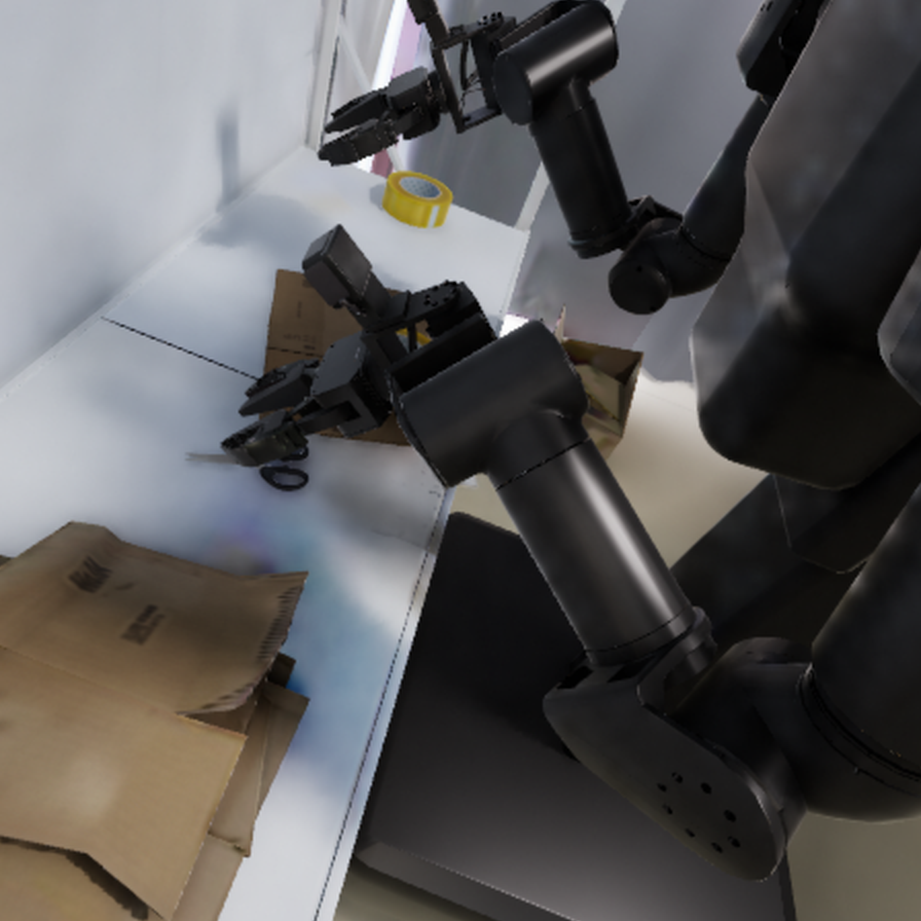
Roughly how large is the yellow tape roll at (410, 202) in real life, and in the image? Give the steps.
Real size ≈ 12.2 cm
Edge pixels: (384, 189), (447, 210)
Size in pixels = √((447 - 384)² + (210 - 189)²) = 66 px
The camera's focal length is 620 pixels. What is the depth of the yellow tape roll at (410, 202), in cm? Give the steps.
Distance = focal length × real size / size in pixels = 620 × 12.2 / 66 = 114.6 cm
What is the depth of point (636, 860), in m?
0.779
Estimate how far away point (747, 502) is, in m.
0.641
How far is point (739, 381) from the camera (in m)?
0.426
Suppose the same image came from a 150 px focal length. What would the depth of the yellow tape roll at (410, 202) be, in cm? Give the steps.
Distance = focal length × real size / size in pixels = 150 × 12.2 / 66 = 27.7 cm
